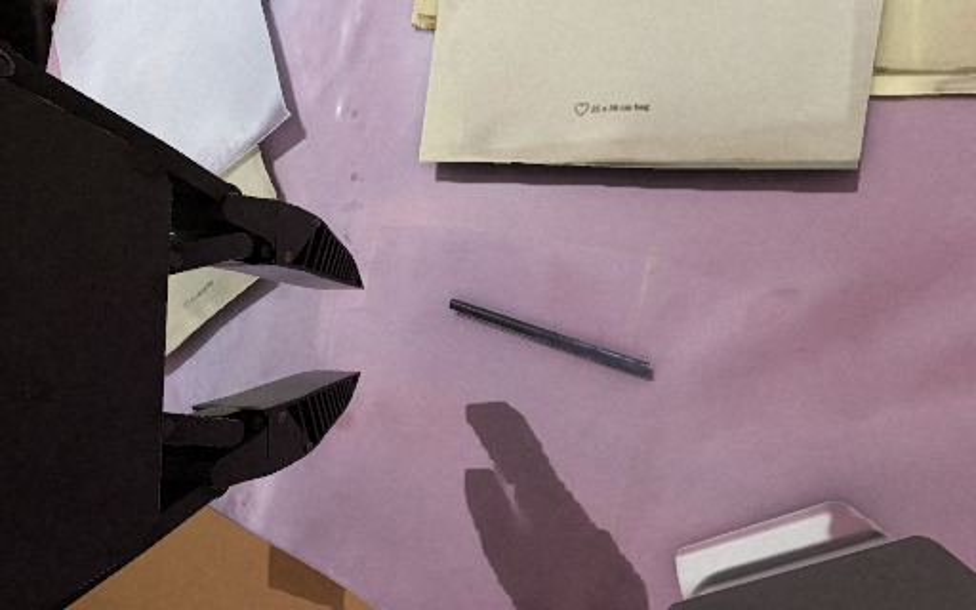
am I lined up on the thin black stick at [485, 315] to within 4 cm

No

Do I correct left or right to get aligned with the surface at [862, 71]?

Right

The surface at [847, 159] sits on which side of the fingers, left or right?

Right

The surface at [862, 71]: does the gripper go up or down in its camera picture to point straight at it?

Up

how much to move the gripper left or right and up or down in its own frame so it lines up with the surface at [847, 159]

Right by 25.7 cm and up by 8.7 cm

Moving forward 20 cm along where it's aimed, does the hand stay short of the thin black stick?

No

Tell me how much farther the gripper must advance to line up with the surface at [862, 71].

3.6 cm

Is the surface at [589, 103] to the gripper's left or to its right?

Right

